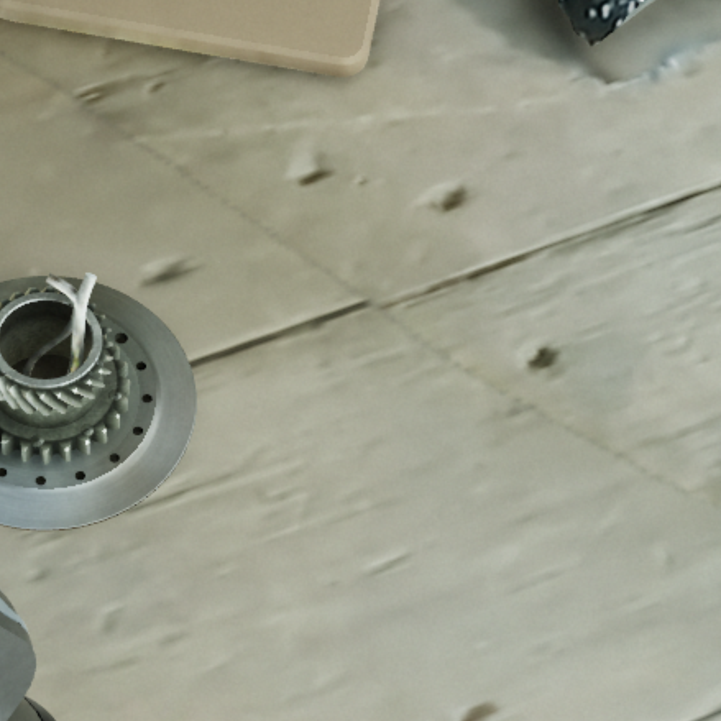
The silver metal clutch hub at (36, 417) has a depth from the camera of 40.5 inches.
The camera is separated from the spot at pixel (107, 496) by 40.7 inches.
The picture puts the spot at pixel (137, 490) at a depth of 40.8 inches.
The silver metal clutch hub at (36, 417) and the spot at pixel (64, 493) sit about 1.1 inches from each other.
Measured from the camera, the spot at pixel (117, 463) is 40.9 inches away.
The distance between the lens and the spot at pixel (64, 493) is 40.6 inches.
